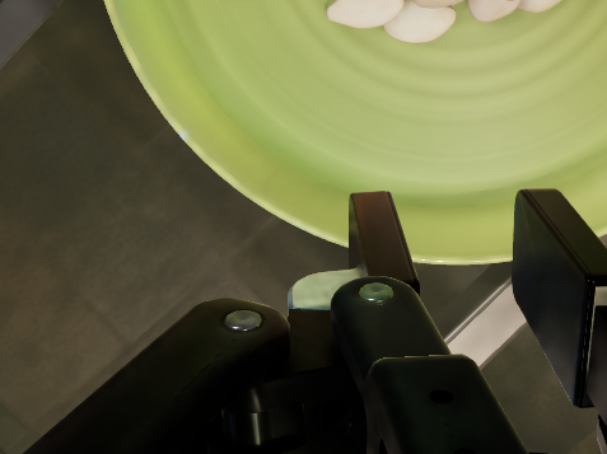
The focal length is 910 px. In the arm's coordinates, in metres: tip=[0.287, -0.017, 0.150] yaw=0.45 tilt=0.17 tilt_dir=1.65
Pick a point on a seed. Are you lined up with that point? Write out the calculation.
Seed: pixel (359, 3)
Where the gripper would land: (376, 156)
Error right in the picture ≈ -0.005 m
Error up in the picture ≈ 0.040 m
Picture right, in the arm's axes = (cos(yaw), sin(yaw)) = (cos(0.45), sin(0.45)) = (0.900, 0.435)
Picture up, in the arm's axes = (-sin(yaw), cos(yaw)) = (-0.435, 0.900)
Move = error right × picture right + error up × picture up = -0.005 × (0.900, 0.435) + 0.040 × (-0.435, 0.900) = (-0.022, 0.034) m
Target = tip + move = (0.287, -0.017) + (-0.022, 0.034) = (0.265, 0.017) m
Distance to move = √((-0.022)² + 0.034²) = 0.040 m
Lined up (within 0.02 m)? 0.040 ≥ 0.02, so no
